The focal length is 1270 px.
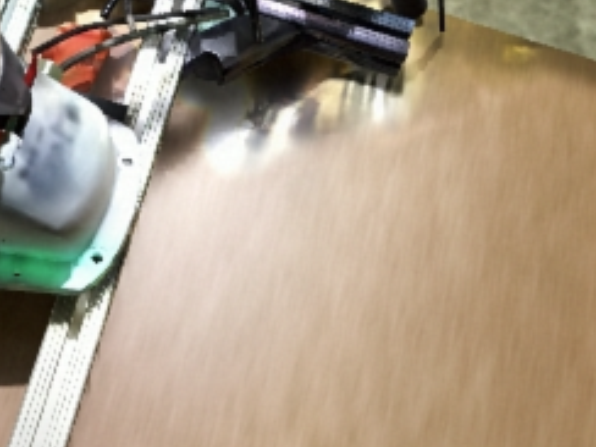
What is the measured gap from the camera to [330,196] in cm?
104.0

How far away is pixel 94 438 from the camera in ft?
3.036

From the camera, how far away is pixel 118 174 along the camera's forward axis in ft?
3.075

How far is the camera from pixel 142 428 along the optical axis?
0.935 meters

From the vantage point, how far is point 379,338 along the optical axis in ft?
3.279

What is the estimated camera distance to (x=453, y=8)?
2136 millimetres

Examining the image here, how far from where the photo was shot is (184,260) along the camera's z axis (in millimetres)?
993

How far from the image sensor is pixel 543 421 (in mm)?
999

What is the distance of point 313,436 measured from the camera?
95.8cm
